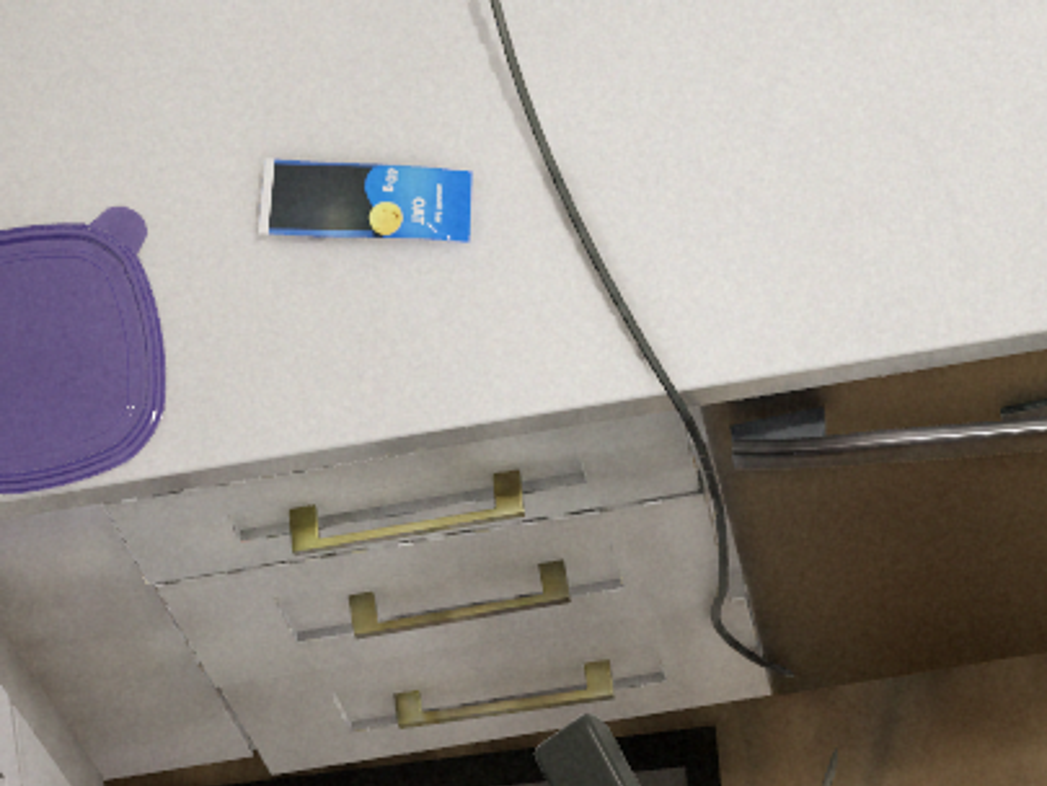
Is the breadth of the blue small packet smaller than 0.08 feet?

No.

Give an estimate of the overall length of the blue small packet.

0.4 feet.

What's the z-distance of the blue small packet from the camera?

13.7 feet.

